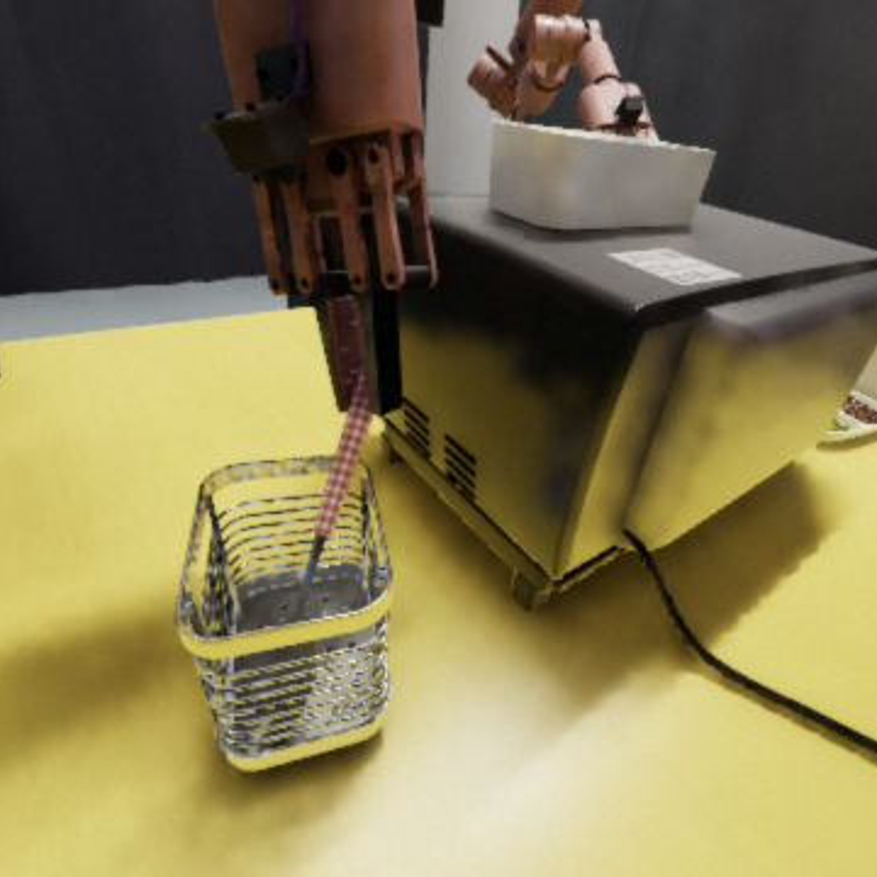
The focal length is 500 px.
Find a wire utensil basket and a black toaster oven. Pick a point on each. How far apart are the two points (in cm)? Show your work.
Wire utensil basket: at (225, 644), depth ≈ 16.9 cm
Black toaster oven: at (549, 366), depth ≈ 24.4 cm
Gap across the image ≈ 15.5 cm
Depth gap = 24.4 − 16.9 = 7.5 cm
Total distance = √(gap across the image² + depth gap²) = √(15.5² + 7.5²) = 17.2 cm
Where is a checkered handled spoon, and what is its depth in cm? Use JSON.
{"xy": [359, 400], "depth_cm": 25.5}
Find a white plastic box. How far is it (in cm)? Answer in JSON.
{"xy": [602, 166], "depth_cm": 28.5}
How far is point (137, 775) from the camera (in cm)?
21.9
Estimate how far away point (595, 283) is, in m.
0.23
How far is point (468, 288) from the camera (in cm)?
28.0
